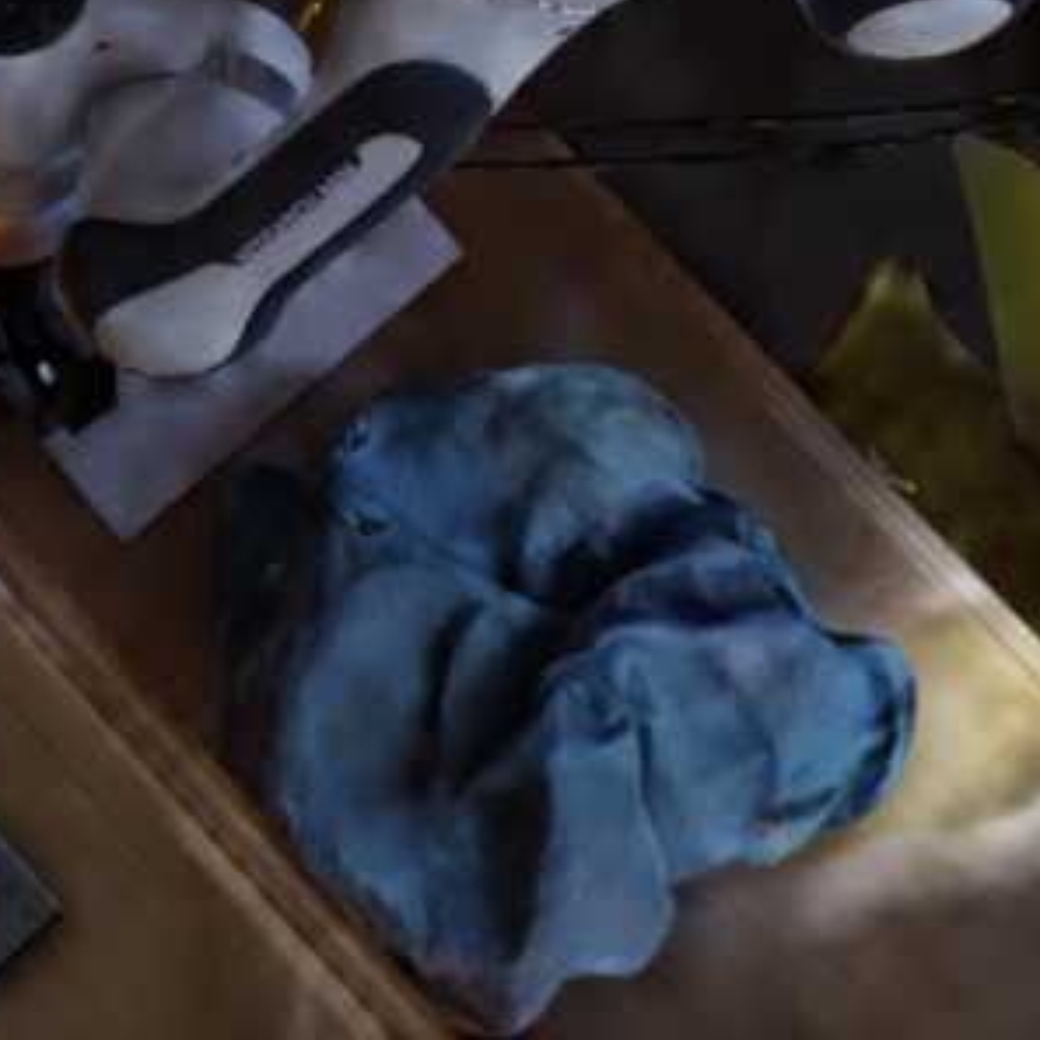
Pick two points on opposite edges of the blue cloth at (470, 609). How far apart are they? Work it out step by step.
True size ≈ 26.4 cm
Endpoints: (331, 451), (703, 873)
Size in the image = √((703 - 331)² + (873 - 451)²) = 563 px
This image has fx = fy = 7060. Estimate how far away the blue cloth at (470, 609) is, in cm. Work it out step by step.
Distance from the camera = focal length × true size / size in the image = 7060 × 26.4 / 563 = 331.1 cm
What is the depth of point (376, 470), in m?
3.287
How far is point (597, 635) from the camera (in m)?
3.205
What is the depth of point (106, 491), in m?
3.401
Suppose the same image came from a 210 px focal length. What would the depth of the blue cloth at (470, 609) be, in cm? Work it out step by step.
Distance from the camera = focal length × true size / size in the image = 210 × 26.4 / 563 = 9.8 cm
